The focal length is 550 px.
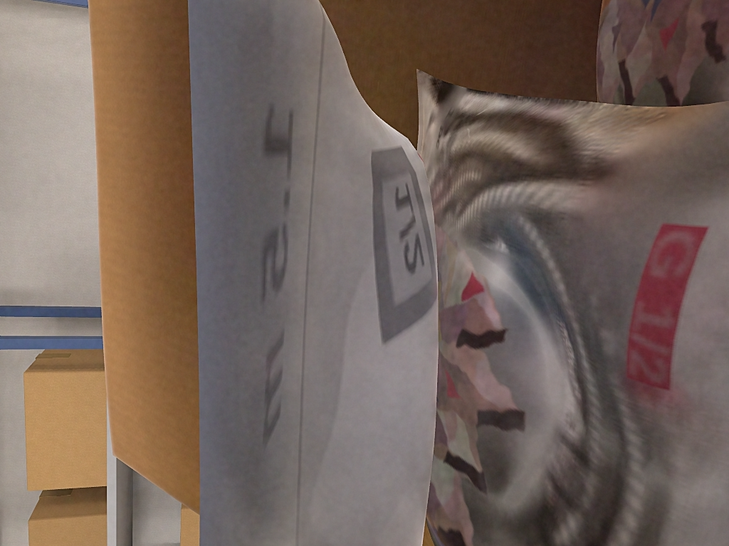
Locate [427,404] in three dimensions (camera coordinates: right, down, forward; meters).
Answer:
(0.012, 0.024, 0.101)

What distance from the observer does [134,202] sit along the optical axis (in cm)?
32.0

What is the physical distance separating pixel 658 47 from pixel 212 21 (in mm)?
269

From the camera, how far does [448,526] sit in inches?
7.21

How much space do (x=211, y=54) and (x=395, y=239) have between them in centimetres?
6.4

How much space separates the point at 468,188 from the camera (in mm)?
182

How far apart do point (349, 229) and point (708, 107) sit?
0.083 m

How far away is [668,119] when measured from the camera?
114 mm

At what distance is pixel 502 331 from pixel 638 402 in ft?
0.164

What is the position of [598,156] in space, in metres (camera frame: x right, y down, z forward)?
(0.052, -0.026, 0.122)

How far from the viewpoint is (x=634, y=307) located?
0.358ft

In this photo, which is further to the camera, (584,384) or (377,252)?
(584,384)

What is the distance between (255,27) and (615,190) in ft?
0.331

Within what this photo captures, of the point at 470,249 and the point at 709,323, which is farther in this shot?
the point at 470,249

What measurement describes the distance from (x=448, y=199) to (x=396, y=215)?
12.4 centimetres

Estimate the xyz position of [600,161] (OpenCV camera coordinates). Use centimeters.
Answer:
(5.2, -2.4, 12.1)

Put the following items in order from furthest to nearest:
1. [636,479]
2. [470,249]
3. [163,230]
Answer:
[163,230] → [470,249] → [636,479]

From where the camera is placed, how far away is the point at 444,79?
1.079 ft

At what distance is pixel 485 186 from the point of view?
0.538 ft

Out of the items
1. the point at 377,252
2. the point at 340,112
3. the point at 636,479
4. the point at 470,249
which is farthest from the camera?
the point at 470,249

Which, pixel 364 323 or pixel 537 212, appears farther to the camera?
pixel 537 212

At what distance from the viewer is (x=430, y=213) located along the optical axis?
11.5 cm

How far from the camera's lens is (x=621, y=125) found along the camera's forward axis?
124mm
